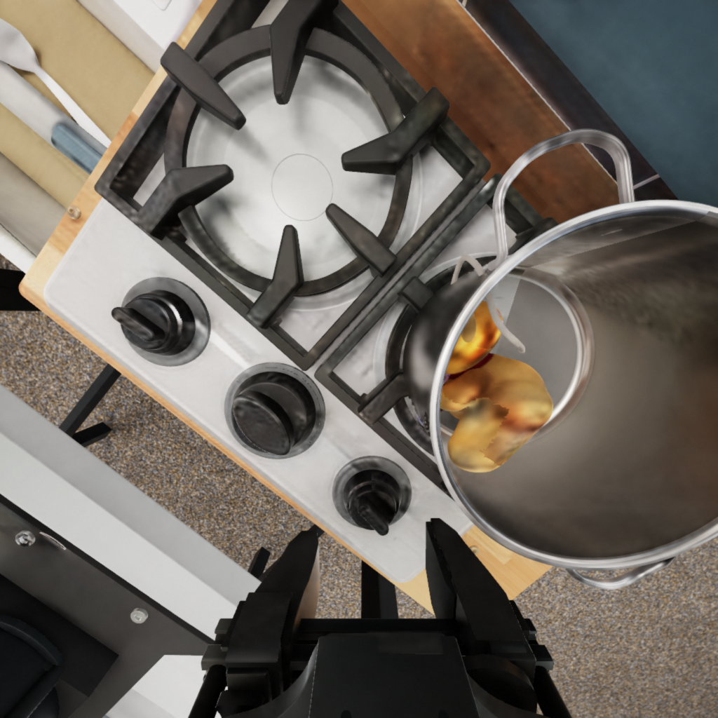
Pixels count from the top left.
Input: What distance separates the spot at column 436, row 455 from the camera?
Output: 6.5 cm.
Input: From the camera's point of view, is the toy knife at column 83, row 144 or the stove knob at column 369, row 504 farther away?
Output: The toy knife.
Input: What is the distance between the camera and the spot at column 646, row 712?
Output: 89.2 cm.
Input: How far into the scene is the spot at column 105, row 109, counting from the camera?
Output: 22.7 cm.
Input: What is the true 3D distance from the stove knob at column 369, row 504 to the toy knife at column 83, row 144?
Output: 36.5 cm.
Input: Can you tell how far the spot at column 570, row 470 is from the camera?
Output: 10.3 cm.
